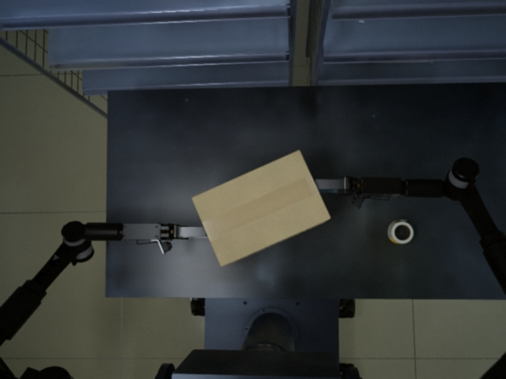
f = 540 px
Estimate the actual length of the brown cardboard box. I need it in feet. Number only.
0.9
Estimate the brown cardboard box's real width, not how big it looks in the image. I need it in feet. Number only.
0.6
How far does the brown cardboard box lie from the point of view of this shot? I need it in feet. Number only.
4.2
